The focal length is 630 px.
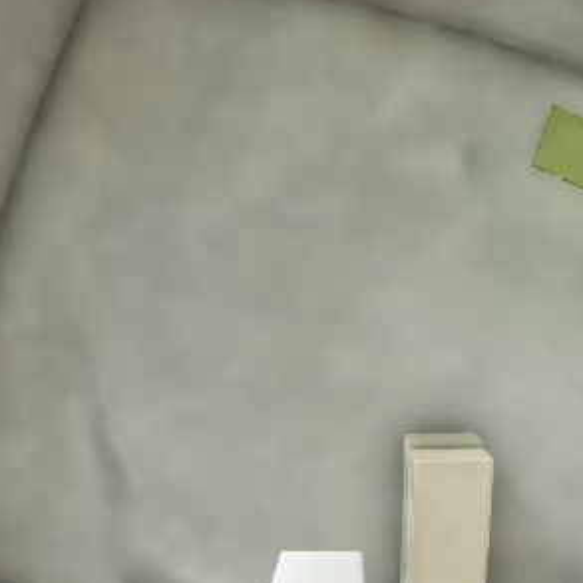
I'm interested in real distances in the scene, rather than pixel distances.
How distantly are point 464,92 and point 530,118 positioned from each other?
0.03 m

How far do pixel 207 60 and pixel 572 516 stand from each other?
0.21 m

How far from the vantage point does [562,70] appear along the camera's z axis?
20.8cm

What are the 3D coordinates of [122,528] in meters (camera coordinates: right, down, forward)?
(-0.064, 0.087, 0.217)

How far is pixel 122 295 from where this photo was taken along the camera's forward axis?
21.9cm

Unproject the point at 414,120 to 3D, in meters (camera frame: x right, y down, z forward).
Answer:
(0.043, -0.060, 0.212)

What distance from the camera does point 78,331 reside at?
0.22 meters

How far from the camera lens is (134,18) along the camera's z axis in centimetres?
22.3

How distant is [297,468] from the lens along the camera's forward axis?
212mm

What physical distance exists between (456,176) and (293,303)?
0.235ft

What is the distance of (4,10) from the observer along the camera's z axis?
18.3 cm

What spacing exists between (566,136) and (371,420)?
12.2 centimetres

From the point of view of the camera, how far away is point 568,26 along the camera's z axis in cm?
18.3

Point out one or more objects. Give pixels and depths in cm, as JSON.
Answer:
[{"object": "wooden block", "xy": [456, 516], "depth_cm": 17.8}, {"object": "green note", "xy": [564, 152], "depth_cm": 20.5}]

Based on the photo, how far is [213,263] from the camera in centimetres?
21.7
